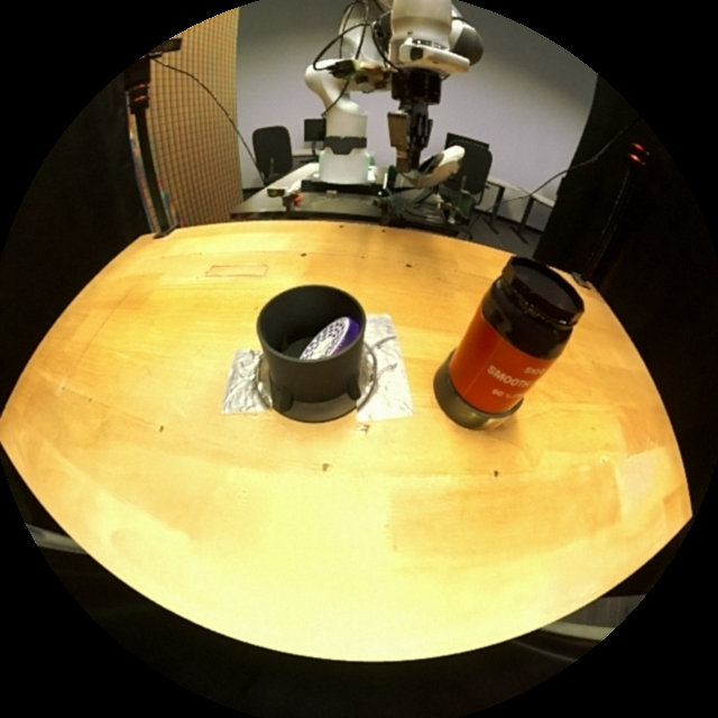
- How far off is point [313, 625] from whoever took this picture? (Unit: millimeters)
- Roughly 100 millimeters.
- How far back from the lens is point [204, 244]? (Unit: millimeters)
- Roughly 393 millimeters.
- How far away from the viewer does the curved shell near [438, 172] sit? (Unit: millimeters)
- Roughly 492 millimeters.
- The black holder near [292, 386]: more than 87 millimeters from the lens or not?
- Yes.
